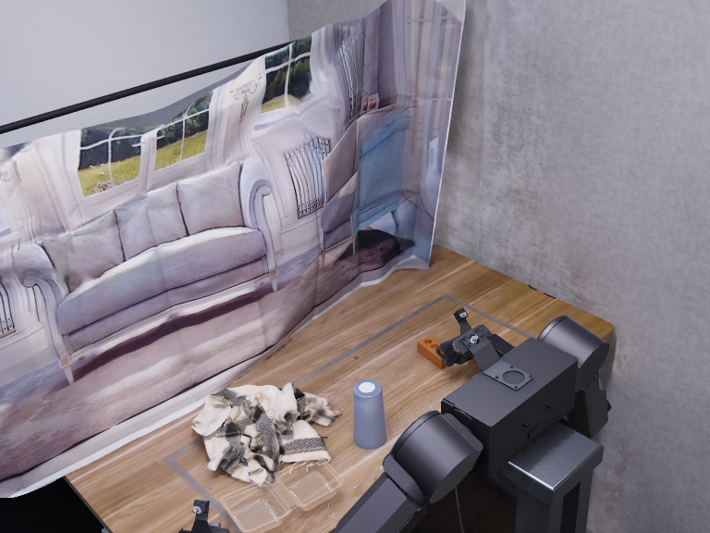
Question: How far into the scene is the blue-gray cup @ (371,413), counting from the camera in metres? Number only.
Answer: 2.11

Question: Tell me the distance between the camera and the clear clamshell container @ (260,512). Report lengths in metres. Number only.
Answer: 2.00

Question: What distance is point (340,6) from the camera at in metres? Number only.
Answer: 3.00

